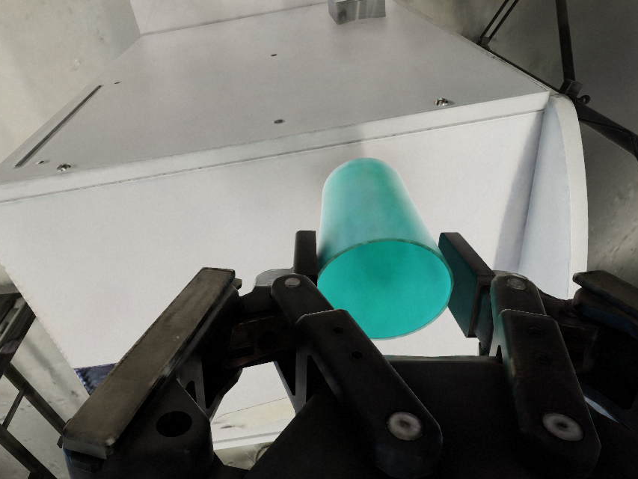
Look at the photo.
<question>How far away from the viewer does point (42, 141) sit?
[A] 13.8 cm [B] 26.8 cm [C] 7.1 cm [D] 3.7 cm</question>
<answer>[B] 26.8 cm</answer>
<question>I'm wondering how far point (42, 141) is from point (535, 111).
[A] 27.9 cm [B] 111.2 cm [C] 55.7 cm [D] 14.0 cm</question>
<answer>[A] 27.9 cm</answer>
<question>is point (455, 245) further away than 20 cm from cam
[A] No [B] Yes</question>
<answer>[A] No</answer>
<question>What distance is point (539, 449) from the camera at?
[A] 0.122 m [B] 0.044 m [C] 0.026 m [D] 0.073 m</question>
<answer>[D] 0.073 m</answer>
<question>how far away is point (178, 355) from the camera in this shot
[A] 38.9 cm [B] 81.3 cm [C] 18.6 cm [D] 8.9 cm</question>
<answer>[D] 8.9 cm</answer>
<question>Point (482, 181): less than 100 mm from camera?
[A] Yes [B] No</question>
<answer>[B] No</answer>
